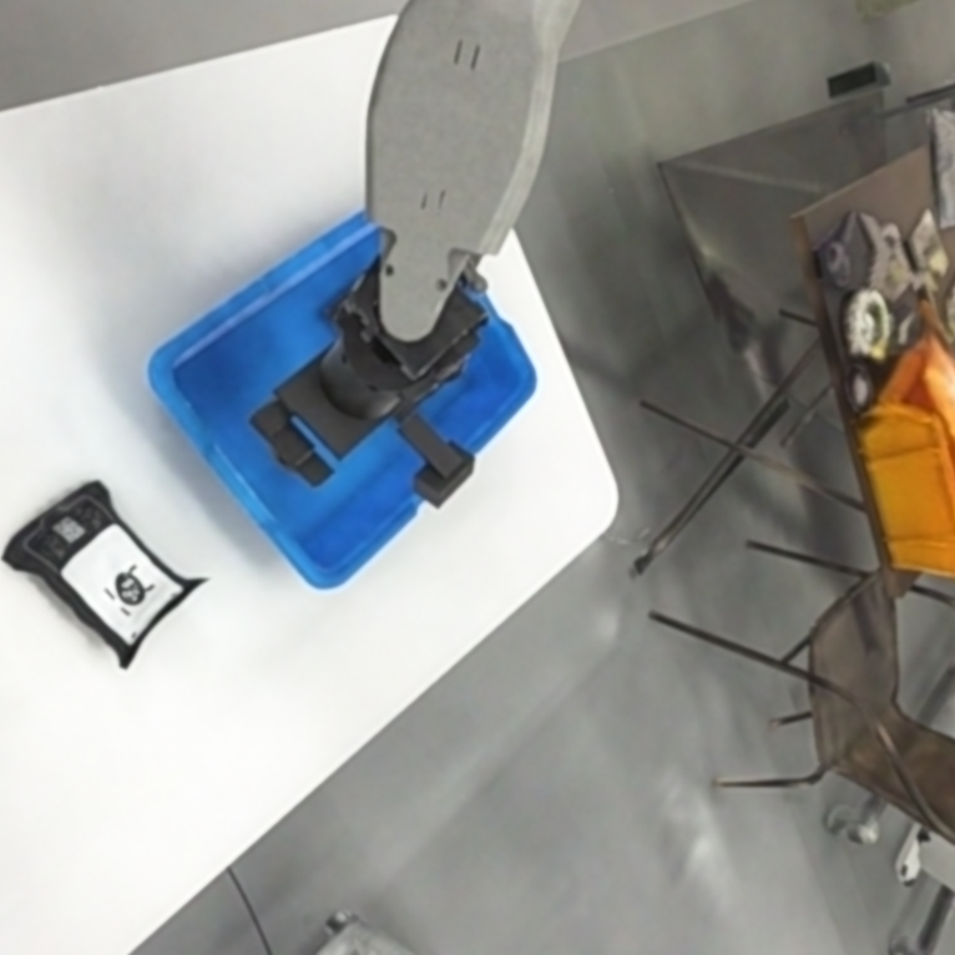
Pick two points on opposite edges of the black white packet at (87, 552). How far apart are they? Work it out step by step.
True span ≈ 11.5 cm
Endpoints: (43, 512), (161, 619)
Span in the image = √((161 - 43)² + (619 - 512)²) = 159 px
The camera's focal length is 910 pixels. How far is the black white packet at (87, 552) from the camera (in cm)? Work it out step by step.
Depth = focal length × true span / span in the image = 910 × 11.5 / 159 = 65.8 cm
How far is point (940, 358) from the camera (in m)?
1.455
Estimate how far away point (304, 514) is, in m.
0.821
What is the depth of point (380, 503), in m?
0.832
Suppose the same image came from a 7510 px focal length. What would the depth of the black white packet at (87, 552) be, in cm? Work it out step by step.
Depth = focal length × true span / span in the image = 7510 × 11.5 / 159 = 543.2 cm
